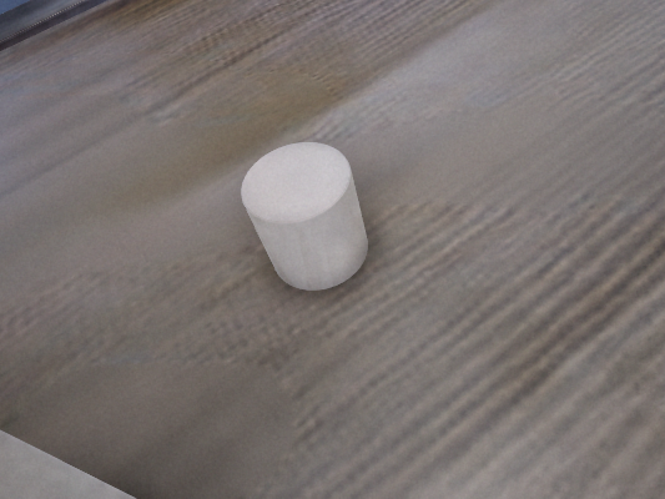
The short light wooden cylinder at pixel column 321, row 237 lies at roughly 13.4 centimeters from the camera.
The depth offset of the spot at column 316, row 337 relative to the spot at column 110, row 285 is -2.6 centimeters.
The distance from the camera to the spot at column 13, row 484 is 7.6 centimeters.
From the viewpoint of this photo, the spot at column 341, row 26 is 23.5 centimeters away.
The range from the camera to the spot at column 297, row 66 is 22.2 centimeters.
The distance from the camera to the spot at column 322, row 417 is 12.8 centimeters.
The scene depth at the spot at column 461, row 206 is 15.9 centimeters.
